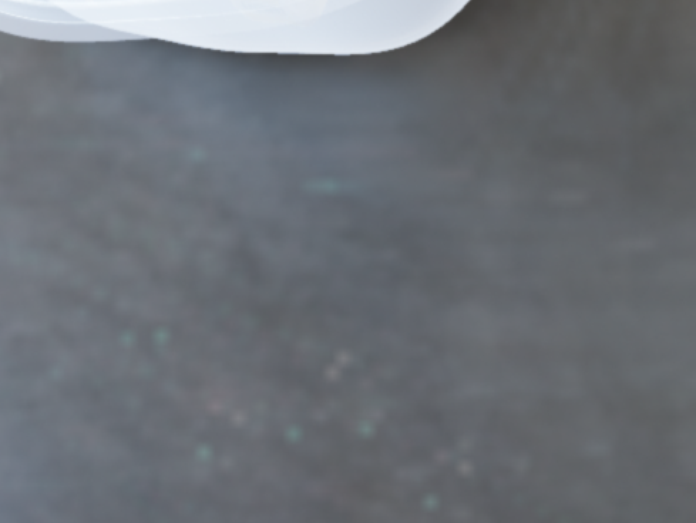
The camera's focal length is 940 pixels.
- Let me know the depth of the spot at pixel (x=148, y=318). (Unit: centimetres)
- About 20.7 centimeters.
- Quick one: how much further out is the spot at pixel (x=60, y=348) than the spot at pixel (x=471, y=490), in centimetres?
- About 4.8 centimeters.
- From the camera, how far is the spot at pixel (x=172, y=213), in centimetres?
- About 21.4 centimeters.
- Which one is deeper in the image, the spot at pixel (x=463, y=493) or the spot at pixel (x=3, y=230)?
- The spot at pixel (x=3, y=230).
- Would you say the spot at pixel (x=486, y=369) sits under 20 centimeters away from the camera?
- Yes.
